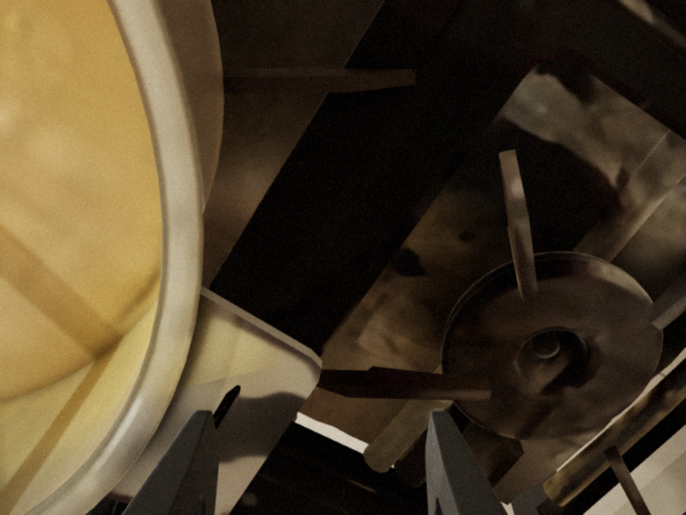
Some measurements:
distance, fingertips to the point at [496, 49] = 205 mm.
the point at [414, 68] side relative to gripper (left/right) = Right.
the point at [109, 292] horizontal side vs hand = Left.
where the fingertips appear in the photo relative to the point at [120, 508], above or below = Above.
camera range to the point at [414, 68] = 284 mm.
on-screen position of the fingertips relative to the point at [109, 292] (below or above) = Below.
